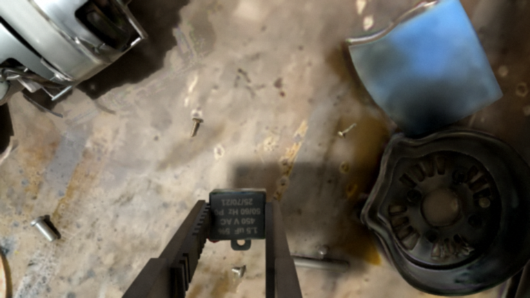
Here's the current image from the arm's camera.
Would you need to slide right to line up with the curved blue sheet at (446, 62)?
yes
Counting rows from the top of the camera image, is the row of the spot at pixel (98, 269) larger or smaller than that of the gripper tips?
larger
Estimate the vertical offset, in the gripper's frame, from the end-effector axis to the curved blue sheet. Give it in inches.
up 3.1 inches
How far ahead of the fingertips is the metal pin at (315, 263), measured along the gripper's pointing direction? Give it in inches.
2.3 inches
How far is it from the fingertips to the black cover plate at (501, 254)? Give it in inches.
8.2 inches
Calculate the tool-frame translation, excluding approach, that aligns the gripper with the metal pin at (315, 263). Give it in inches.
right 2.1 inches, down 2.8 inches
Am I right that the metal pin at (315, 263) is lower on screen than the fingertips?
yes
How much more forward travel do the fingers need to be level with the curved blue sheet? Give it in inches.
2.8 inches
